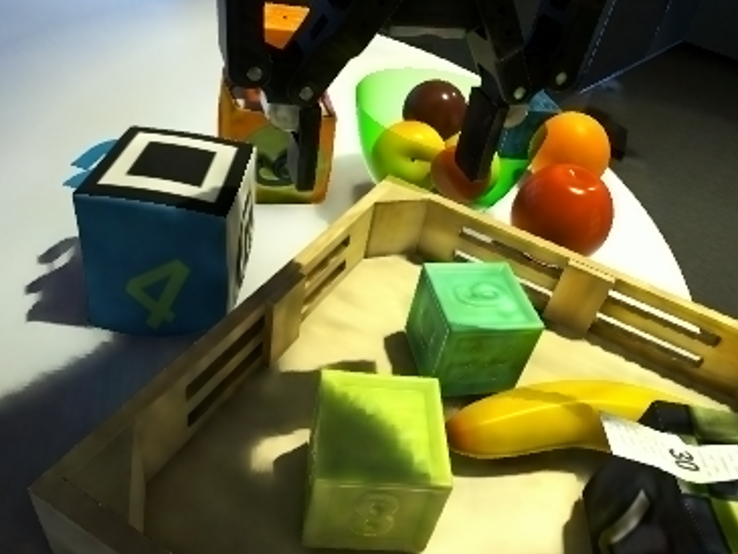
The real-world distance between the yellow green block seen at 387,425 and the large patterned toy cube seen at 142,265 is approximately 15.9 centimeters.
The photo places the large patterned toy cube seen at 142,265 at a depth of 30.2 centimeters.
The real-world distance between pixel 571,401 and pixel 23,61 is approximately 58.4 centimeters.
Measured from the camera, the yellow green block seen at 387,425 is 23.5 centimeters away.
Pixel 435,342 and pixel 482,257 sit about 10.6 centimeters from each other.
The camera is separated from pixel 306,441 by 28.3 centimeters.
